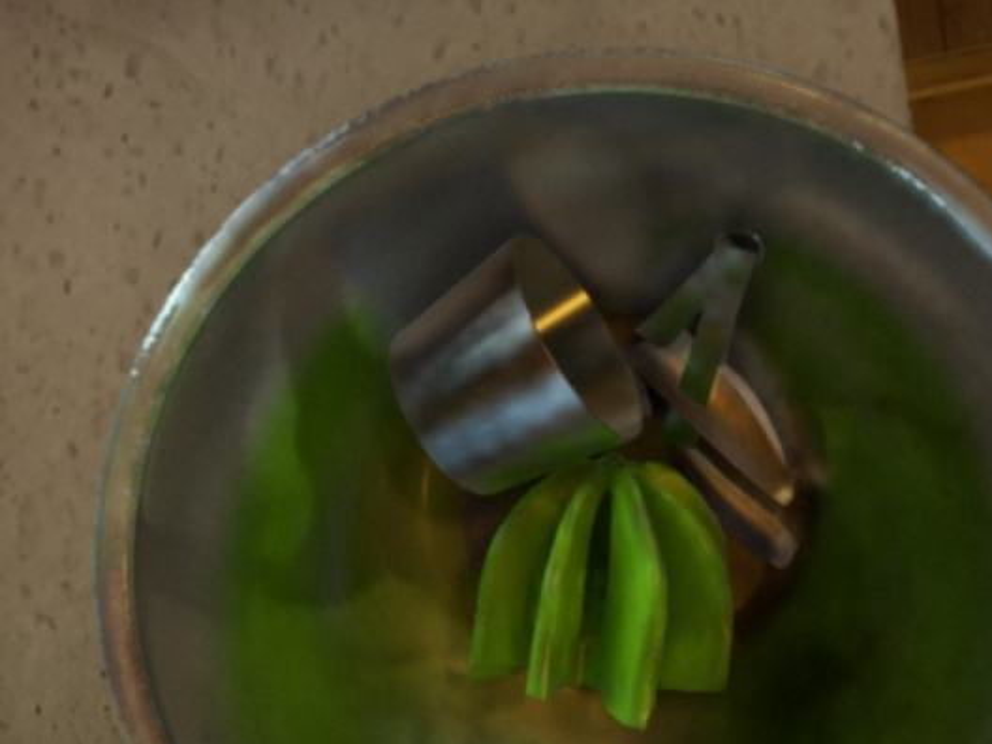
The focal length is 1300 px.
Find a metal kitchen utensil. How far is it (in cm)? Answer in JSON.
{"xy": [667, 350], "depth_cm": 30.3}
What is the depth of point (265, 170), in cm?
30.6
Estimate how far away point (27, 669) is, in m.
0.328
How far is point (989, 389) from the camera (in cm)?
27.1
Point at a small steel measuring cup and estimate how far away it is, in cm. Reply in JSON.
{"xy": [481, 369], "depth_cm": 25.9}
